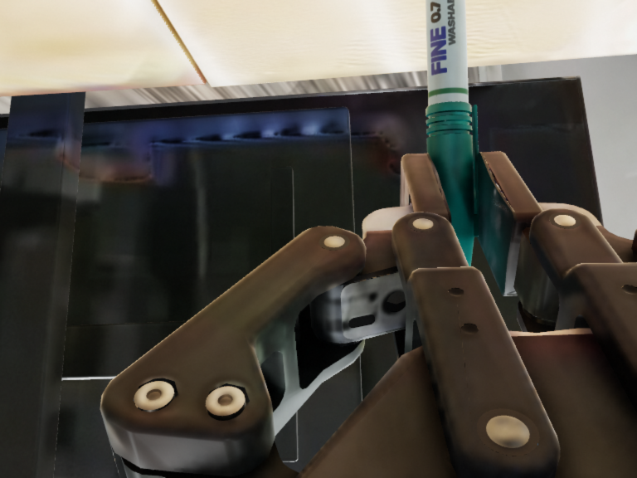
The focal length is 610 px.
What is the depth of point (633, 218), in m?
1.415
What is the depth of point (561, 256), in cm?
11.0
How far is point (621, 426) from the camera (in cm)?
7.9
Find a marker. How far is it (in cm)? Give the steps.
Location: (444, 21)
Endpoints: (427, 53), (466, 51)
Size in the image = √((466 - 427)² + (53 - 51)²) = 39 px
Real size ≈ 1.0 cm
Distance = focal length · real size / size in the image = 610 · 1.0 / 39 = 15.6 cm
